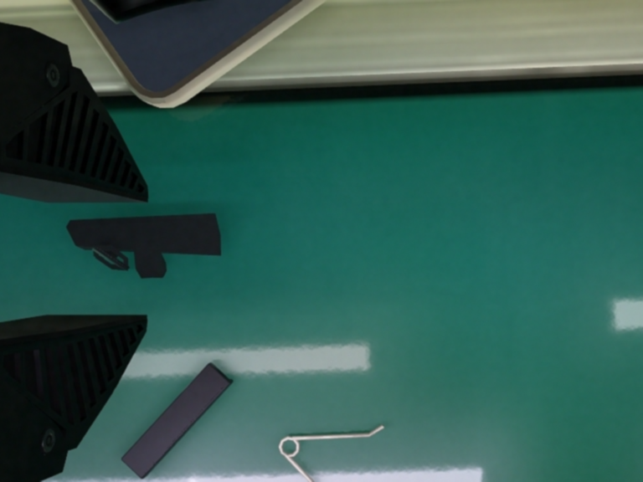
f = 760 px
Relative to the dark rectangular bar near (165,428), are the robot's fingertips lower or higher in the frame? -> higher
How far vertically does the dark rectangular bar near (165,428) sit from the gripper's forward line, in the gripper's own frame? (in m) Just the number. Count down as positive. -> 0.050
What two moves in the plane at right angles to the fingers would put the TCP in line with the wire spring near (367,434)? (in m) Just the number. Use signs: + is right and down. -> [0.069, 0.052]
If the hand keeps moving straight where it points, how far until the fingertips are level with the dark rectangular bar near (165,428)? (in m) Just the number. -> 0.026
